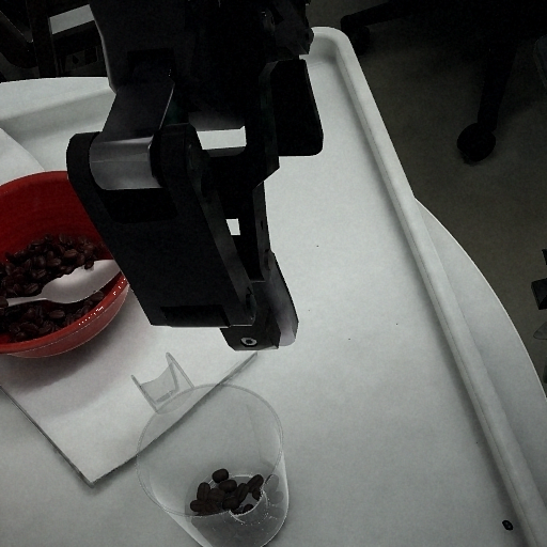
The distance from the camera to the point at (x=443, y=65) exceeds that to the clear measuring cup @ (x=249, y=428) by 1328 mm.
In this image, the depth of the office chair @ (x=503, y=42) is roughly 1668 mm.
The point at (x=353, y=28) sits deeper in the scene than the point at (x=255, y=181), by 1651 mm.
Looking through the camera, the point at (x=393, y=196) is about 663 mm away.
As for the point at (x=180, y=306) and the point at (x=510, y=262), the farther away is the point at (x=510, y=262).
